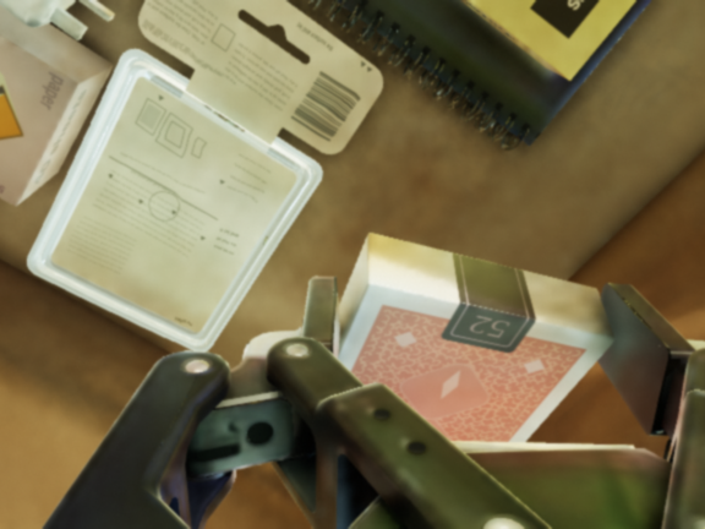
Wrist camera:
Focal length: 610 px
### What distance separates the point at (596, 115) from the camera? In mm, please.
295 millimeters

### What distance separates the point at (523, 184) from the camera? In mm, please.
309 millimeters

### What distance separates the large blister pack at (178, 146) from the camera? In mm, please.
272 millimeters

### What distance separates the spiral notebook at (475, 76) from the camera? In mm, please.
274 millimeters

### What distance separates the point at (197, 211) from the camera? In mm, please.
287 millimeters

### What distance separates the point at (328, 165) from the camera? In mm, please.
301 millimeters

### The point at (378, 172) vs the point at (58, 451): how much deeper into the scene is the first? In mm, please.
44 millimeters

